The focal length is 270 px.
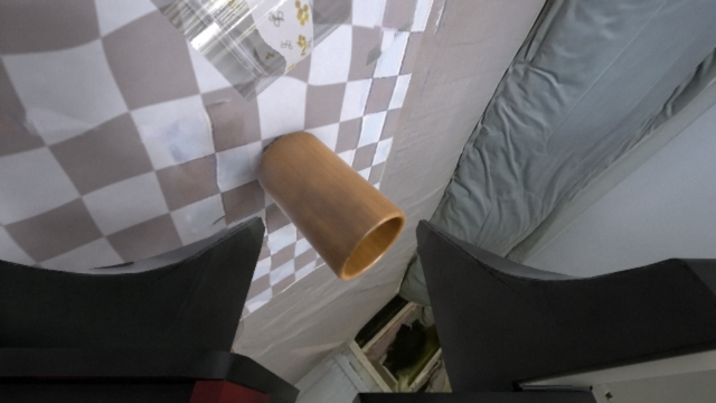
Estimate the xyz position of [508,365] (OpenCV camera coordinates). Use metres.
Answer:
(0.040, 0.044, 0.071)

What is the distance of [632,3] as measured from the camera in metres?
0.531

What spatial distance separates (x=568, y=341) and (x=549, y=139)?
0.916 m

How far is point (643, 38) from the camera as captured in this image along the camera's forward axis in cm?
58.2

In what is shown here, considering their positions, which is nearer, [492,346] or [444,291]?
[492,346]

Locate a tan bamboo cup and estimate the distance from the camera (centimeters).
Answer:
(338, 233), 18.4 centimeters

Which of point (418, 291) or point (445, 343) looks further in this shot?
point (418, 291)

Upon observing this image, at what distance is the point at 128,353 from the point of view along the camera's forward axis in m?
0.026

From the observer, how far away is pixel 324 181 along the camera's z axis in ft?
0.662

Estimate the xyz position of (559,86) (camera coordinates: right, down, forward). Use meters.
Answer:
(0.499, -0.283, 0.661)

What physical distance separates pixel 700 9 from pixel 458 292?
2.988 feet

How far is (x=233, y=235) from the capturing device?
4.38 inches

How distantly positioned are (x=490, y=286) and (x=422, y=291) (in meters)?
1.380

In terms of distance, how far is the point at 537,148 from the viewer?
80.1cm

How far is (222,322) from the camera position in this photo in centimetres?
10.6

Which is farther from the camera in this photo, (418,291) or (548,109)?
(418,291)

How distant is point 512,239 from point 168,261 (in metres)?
1.318

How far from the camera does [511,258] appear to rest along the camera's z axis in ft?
4.354
